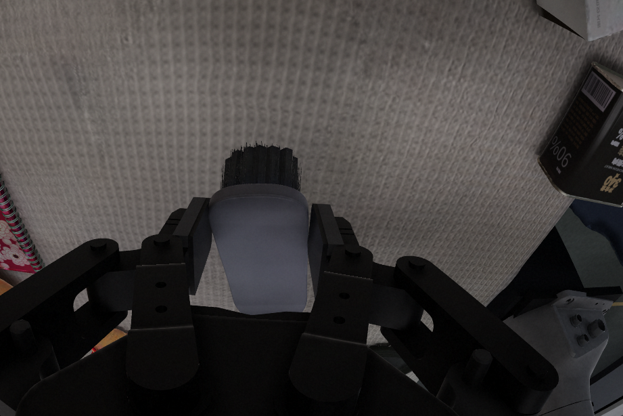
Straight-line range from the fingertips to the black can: 24.5 centimetres.
